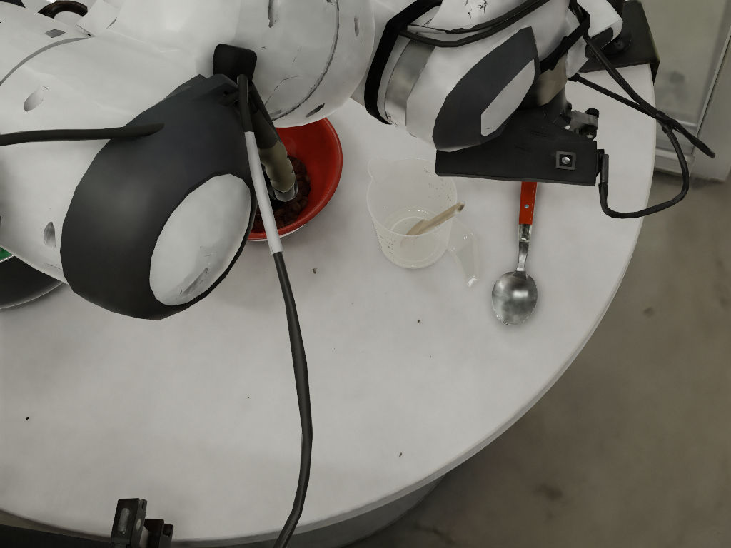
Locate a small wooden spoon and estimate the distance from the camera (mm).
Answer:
(453, 210), 1075 mm

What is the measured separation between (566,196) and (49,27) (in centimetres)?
71.1

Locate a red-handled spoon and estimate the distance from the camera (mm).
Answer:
[511, 295], 1161 mm

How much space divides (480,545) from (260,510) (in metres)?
0.772

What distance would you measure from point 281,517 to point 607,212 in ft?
1.270

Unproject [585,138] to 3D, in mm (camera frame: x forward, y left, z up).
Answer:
(989, -176, 109)

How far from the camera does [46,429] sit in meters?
1.133

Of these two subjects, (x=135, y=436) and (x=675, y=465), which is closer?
(x=135, y=436)

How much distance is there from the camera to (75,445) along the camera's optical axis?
1125 mm

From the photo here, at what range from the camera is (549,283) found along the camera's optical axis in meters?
1.167

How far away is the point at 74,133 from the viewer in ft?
1.678

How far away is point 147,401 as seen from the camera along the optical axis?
3.738ft

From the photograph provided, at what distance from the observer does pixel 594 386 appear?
188.6cm

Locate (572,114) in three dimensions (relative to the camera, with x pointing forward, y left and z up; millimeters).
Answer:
(1090, -182, 141)

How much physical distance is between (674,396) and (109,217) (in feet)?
4.844

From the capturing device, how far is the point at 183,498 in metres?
1.097

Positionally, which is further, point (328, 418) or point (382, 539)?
point (382, 539)

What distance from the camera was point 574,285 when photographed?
1.165 m
